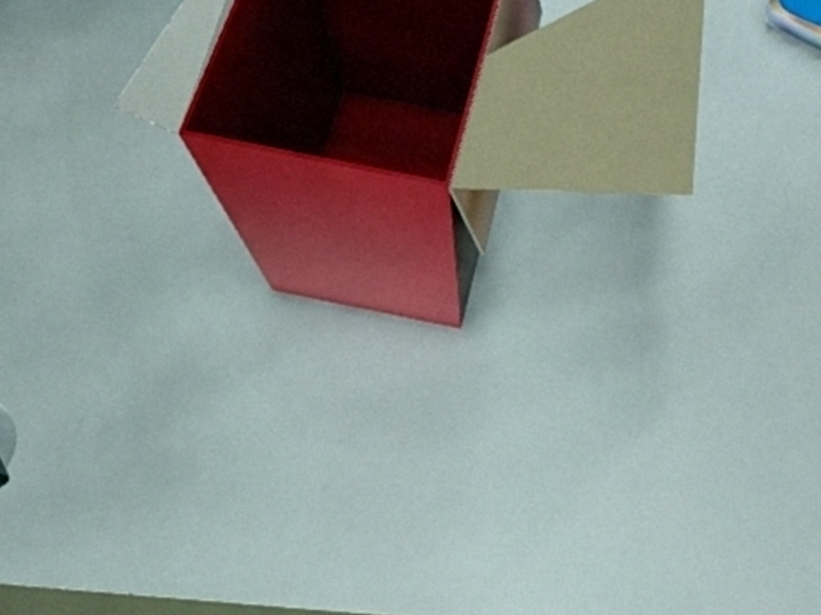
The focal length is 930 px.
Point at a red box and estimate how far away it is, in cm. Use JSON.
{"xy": [337, 29], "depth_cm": 75.6}
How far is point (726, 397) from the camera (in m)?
0.739
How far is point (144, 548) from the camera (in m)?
0.672
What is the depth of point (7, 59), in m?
0.846
